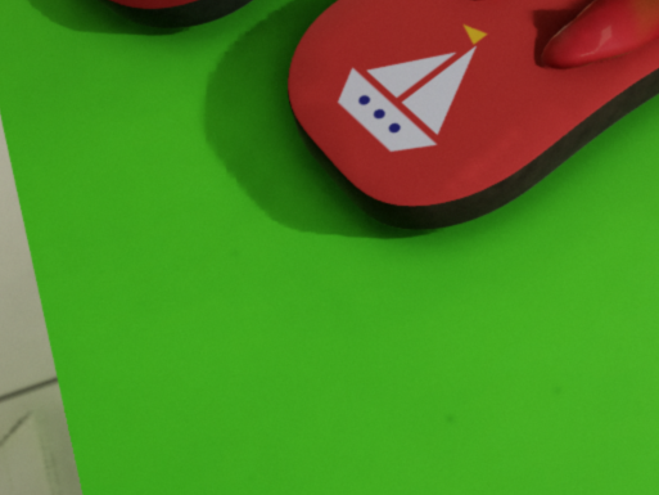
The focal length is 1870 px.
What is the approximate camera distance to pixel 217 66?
1.341 feet

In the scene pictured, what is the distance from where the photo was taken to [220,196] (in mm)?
391

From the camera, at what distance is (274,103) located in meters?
0.401

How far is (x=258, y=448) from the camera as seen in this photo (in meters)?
0.360

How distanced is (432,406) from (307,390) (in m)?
0.025

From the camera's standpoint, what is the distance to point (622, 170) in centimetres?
38.0

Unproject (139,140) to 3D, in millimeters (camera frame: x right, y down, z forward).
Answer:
(-41, -23, 401)

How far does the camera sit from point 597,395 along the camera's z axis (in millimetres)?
355

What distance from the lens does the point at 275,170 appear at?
392 mm

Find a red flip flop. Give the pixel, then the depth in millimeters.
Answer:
(529,3), 388 millimeters

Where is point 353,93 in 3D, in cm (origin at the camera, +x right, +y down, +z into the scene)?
(0.5, -3.2, 38.3)

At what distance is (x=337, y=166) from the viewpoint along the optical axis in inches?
14.74
